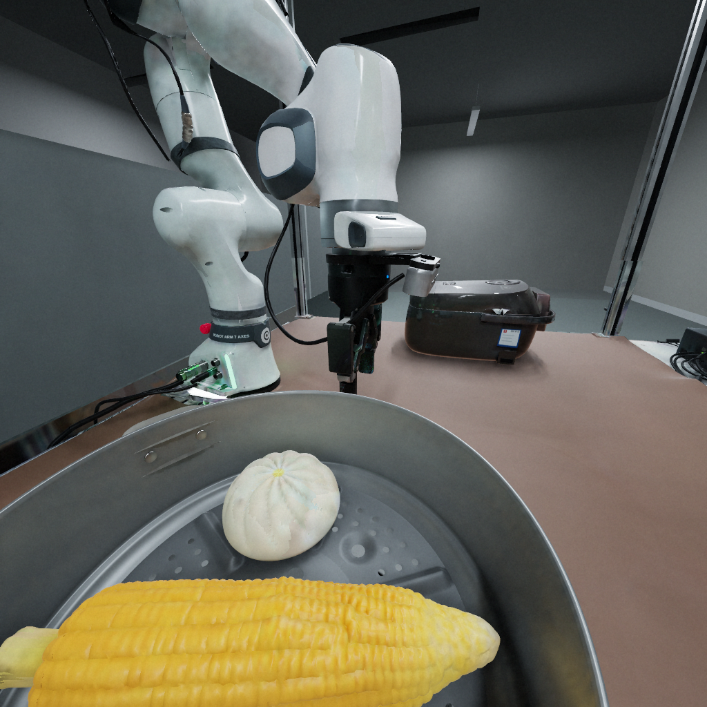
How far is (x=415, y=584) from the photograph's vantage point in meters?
0.174

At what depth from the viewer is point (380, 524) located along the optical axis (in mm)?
216

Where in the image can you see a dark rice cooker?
[498,307]

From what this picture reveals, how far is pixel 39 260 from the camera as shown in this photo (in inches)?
34.59

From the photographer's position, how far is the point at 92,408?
103.9 centimetres

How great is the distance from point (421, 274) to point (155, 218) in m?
0.457

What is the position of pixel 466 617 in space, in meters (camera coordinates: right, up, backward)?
(0.050, -0.118, -0.133)

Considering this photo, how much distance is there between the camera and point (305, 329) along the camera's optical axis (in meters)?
1.136

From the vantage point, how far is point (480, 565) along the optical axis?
0.580ft

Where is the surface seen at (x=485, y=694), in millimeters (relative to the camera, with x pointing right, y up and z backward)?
(60, -156, -136)

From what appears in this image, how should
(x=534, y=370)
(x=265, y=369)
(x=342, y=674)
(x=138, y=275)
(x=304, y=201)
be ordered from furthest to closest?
(x=138, y=275) > (x=534, y=370) > (x=265, y=369) > (x=304, y=201) > (x=342, y=674)

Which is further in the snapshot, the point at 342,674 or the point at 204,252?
the point at 204,252

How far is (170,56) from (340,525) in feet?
2.370

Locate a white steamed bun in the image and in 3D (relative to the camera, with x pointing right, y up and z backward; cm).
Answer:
(288, 487), at (-4.2, -8.8, -19.5)

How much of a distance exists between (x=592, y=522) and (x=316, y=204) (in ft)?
1.724

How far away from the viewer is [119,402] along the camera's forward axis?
54.6 cm

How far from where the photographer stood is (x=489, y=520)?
164mm

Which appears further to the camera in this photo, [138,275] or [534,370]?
[138,275]

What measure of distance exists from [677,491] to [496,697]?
1.524 ft
